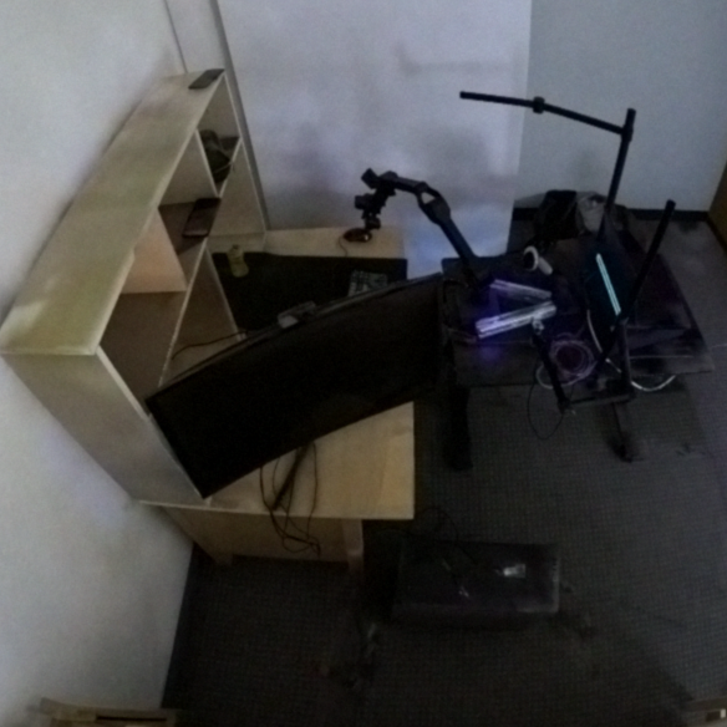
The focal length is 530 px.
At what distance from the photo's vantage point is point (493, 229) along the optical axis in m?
2.557

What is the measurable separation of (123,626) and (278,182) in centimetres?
196.8

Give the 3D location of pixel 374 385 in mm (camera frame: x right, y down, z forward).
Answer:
(28, 57, 1388)

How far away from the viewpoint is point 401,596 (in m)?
1.569

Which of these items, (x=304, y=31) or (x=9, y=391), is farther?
(x=304, y=31)

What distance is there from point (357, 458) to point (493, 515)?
94.5 centimetres

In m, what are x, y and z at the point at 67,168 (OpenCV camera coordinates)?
(-0.737, -0.495, 1.122)

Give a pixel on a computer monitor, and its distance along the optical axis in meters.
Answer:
(248, 392), 1.181 meters

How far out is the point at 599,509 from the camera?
7.075ft

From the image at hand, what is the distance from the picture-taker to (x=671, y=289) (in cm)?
173.3

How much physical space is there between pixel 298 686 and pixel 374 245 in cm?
175.9

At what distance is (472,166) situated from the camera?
2260 mm

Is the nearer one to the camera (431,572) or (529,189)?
(431,572)

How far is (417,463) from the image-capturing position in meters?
2.343

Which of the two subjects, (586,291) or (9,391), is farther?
(586,291)

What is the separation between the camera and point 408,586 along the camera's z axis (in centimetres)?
158.7

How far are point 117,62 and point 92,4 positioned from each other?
0.221 meters

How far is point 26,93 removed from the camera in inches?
35.98
